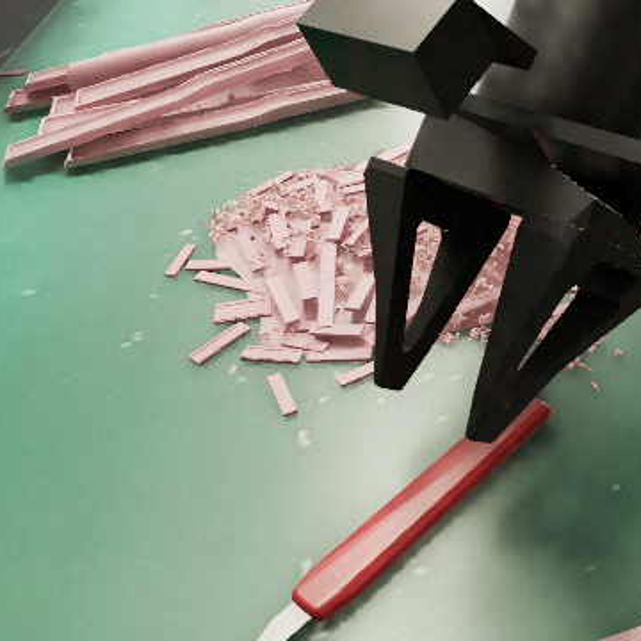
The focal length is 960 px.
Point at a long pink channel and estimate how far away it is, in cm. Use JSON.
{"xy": [251, 70], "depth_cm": 59.6}
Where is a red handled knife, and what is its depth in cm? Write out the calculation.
Position in the image: (437, 485)
Endpoints: (386, 504), (417, 539)
Size in the image = √((417 - 386)² + (539 - 504)²) = 47 px
Real size ≈ 1.6 cm
Depth = focal length × real size / size in the image = 960 × 1.6 / 47 = 32.7 cm
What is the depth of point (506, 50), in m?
0.265
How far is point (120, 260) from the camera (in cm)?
50.1
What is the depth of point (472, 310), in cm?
40.2
